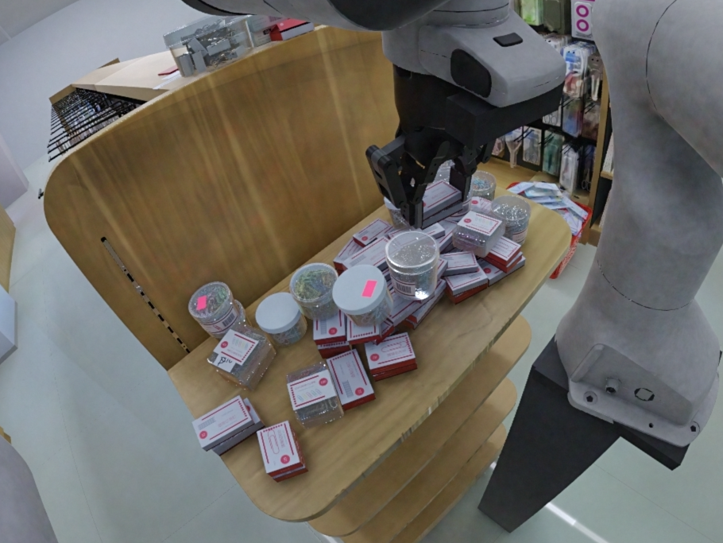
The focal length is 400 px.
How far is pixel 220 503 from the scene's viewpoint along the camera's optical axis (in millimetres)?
1255

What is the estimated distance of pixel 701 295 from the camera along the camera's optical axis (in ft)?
4.666

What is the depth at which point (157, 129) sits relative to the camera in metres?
0.388

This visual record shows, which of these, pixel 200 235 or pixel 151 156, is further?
pixel 200 235

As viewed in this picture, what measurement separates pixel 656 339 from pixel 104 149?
57.4cm

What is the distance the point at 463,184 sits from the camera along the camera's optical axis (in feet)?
1.238

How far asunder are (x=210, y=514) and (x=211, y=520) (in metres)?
0.024

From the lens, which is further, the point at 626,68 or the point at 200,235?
the point at 200,235

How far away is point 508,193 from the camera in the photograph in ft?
2.147

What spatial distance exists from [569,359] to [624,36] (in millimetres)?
320

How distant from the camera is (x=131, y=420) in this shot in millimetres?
1589

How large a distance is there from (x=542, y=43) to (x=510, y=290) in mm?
359

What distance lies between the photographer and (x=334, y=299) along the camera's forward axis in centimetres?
43.8

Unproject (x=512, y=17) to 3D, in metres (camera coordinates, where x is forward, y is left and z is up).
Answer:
(0.215, -0.098, 0.166)

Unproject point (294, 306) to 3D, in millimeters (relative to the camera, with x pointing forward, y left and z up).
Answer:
(506, 85, -44)

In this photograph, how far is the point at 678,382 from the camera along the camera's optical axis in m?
0.289

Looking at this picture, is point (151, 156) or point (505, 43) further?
point (151, 156)

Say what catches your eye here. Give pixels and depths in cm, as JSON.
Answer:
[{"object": "paper clip carton", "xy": [271, 445], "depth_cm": 39.4}]
